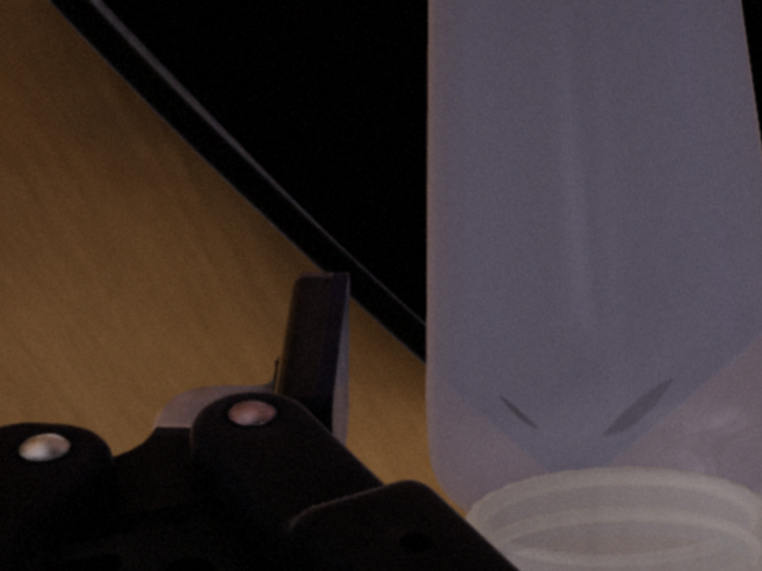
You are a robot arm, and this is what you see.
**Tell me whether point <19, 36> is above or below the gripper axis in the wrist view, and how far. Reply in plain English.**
The vertical component of point <19, 36>'s offset from the gripper axis, in the wrist image, is 1.4 cm up.

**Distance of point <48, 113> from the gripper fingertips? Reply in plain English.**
From the end effector fingertips to point <48, 113> it is 14.6 cm.

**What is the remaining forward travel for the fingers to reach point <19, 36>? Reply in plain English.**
Counting only the direction the gripper points, point <19, 36> is ahead of the jaw tips by 10.9 cm.

